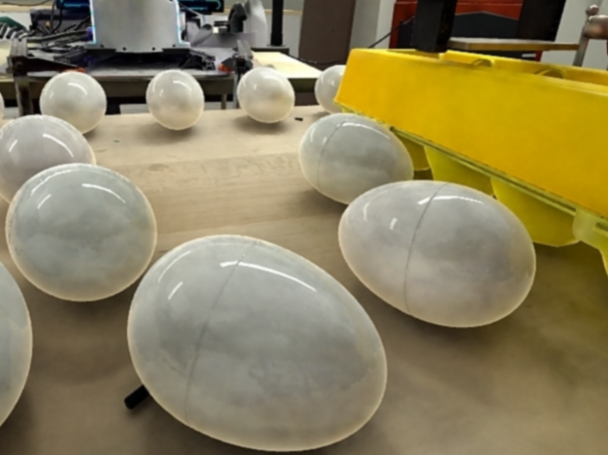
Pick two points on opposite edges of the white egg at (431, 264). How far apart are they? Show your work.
Actual size ≈ 4.2 cm
Opposite edges: (414, 316), (458, 185)
Apparent size = sqrt((458 - 414)^2 + (316 - 185)^2) = 138 px
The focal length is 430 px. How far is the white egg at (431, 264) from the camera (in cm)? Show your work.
Depth = focal length * actual size / apparent size = 430 * 4.2 / 138 = 13.1 cm
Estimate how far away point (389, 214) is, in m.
0.131
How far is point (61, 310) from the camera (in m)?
0.143
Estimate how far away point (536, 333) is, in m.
0.138
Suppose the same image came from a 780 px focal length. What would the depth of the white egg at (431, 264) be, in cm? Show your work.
Depth = focal length * actual size / apparent size = 780 * 4.2 / 138 = 23.7 cm
